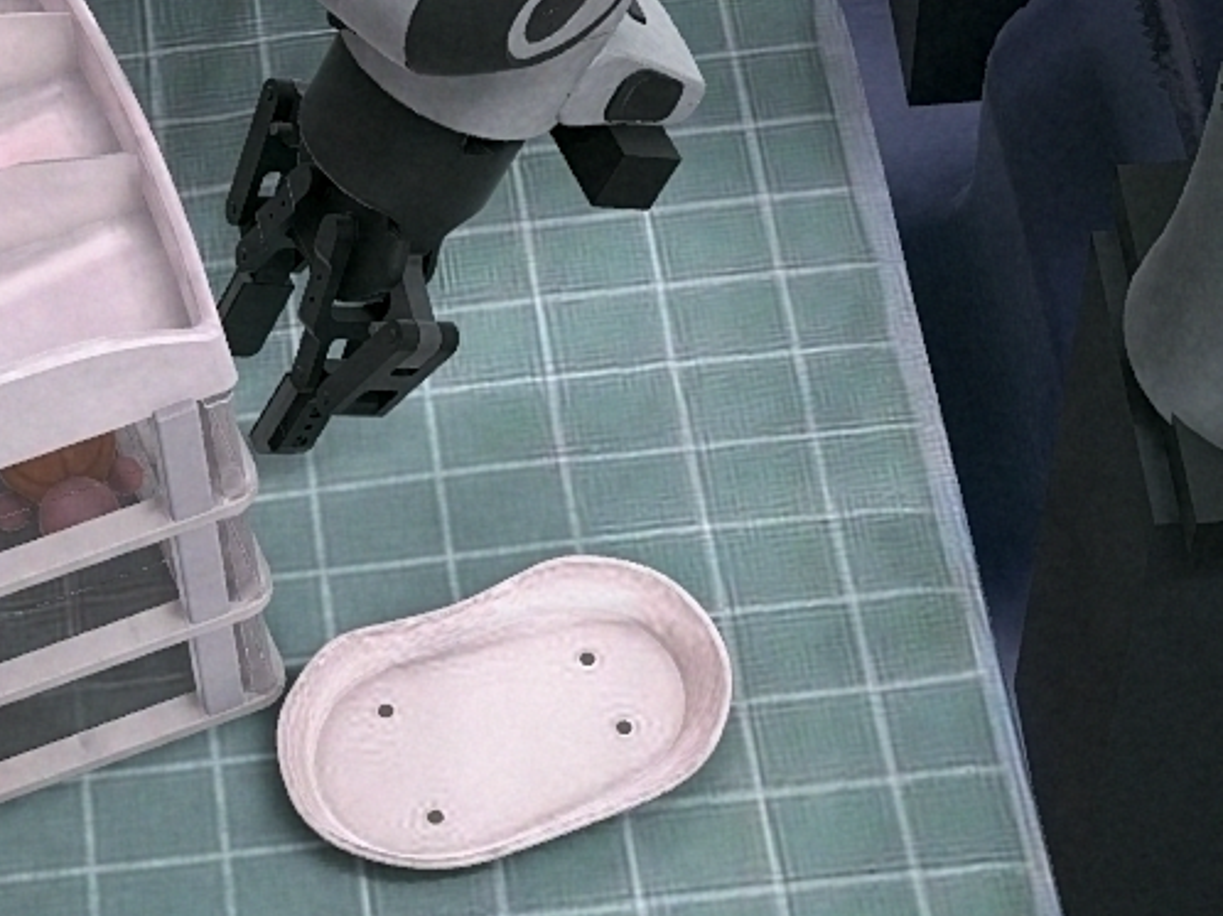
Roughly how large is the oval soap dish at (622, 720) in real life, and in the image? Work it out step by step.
Physical span ≈ 16.5 cm
Opposite edges: (287, 794), (721, 637)
Span in pixels = √((721 − 287)² + (794 − 637)²) = 462 px
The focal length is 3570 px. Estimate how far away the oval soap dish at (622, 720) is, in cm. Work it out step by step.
Depth = focal length × physical span ÷ span in pixels = 3570 × 16.5 ÷ 462 = 127.5 cm
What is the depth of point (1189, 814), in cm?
149.2
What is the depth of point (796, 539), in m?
1.32
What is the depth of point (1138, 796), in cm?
147.8
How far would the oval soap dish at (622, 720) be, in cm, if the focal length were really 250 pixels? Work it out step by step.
Depth = focal length × physical span ÷ span in pixels = 250 × 16.5 ÷ 462 = 8.9 cm
